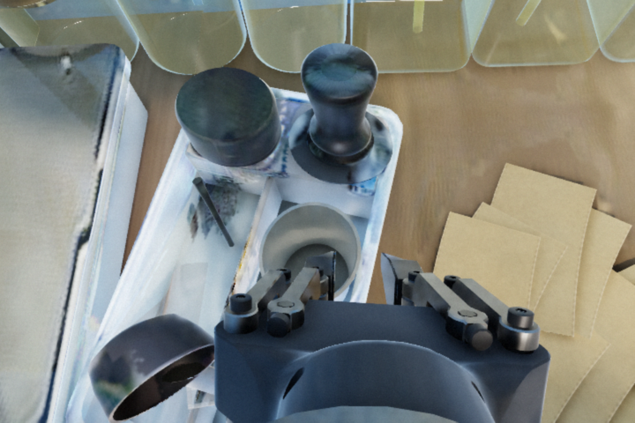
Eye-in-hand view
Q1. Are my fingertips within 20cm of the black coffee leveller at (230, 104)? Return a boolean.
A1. true

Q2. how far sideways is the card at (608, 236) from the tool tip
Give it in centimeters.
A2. Should be 17.0cm to the right.

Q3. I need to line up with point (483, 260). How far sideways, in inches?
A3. Close to 3.5in to the right.

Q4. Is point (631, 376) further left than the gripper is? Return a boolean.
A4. false

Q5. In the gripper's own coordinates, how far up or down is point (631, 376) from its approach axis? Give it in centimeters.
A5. Move 7.4cm down.

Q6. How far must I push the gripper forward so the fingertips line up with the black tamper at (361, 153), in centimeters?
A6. Something like 4.6cm.

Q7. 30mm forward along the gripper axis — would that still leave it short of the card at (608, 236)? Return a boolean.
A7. true

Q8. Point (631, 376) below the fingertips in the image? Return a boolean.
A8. True.

